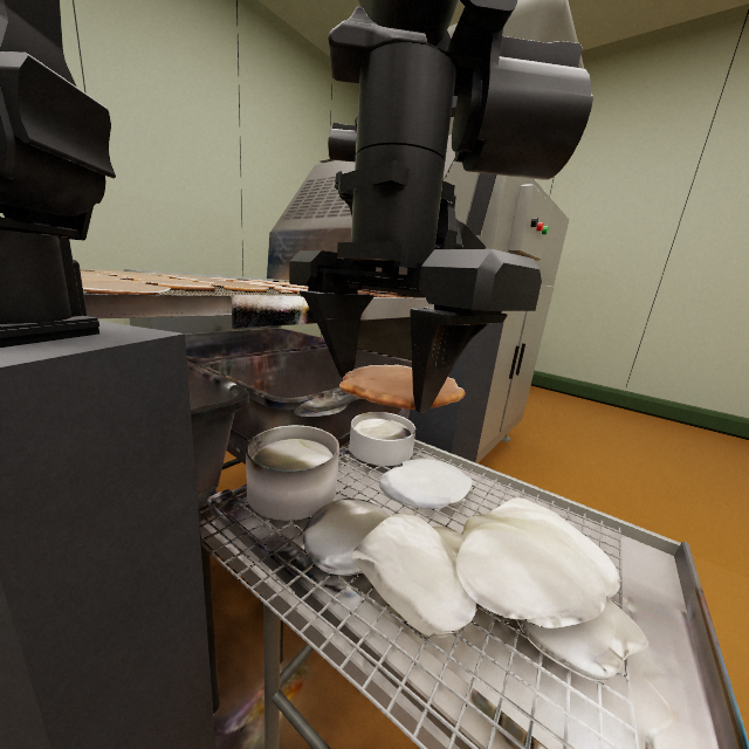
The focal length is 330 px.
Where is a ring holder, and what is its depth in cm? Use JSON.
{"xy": [287, 497], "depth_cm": 45.0}
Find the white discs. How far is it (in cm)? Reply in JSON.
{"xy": [531, 586], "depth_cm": 33.6}
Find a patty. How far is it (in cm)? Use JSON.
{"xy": [398, 383], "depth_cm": 25.5}
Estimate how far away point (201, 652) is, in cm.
36.9
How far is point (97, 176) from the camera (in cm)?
22.3
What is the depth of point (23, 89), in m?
0.165
